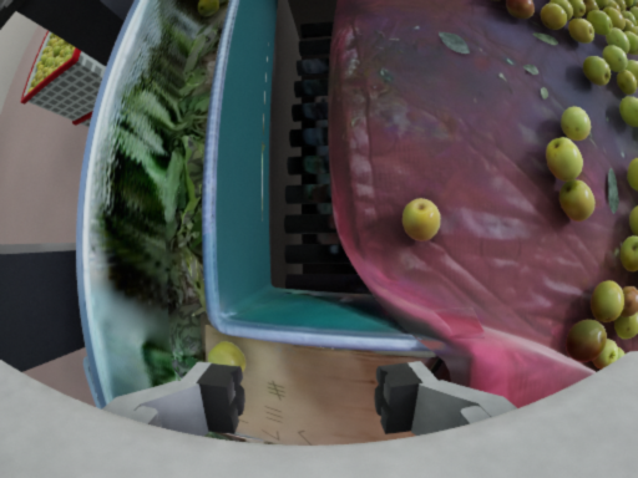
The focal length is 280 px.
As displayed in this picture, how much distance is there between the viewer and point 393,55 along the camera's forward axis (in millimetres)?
210

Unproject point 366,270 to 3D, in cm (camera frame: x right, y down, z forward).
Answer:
(3.6, 2.4, 20.4)

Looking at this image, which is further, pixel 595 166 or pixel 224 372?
pixel 595 166

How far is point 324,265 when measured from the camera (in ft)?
1.693

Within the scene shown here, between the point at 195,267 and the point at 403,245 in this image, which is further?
the point at 195,267

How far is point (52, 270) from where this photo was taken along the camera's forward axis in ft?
0.759

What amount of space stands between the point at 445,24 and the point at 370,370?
339mm

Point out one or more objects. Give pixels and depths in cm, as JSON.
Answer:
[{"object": "plum", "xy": [424, 227], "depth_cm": 17.6}, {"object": "leaf", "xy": [193, 50], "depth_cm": 25.0}]

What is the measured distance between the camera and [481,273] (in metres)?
0.196

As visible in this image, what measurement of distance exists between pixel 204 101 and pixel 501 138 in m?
0.287

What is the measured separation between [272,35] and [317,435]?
41.9cm

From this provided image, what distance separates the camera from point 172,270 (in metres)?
0.246

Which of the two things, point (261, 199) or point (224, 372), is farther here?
point (261, 199)

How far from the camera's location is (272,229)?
32.4cm

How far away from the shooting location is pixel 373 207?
212mm

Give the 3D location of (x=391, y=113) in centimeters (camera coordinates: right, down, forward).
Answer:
(6.1, -10.5, 21.0)

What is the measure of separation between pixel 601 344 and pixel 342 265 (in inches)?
16.84

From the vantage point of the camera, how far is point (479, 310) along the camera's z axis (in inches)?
7.53
